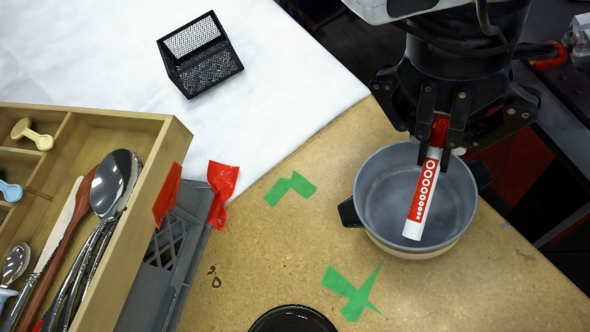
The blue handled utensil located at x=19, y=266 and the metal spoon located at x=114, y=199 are twelve centimetres apart.
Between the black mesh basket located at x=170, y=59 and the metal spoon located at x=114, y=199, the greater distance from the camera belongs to the black mesh basket.
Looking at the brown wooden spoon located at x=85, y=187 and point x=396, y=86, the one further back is the brown wooden spoon located at x=85, y=187.
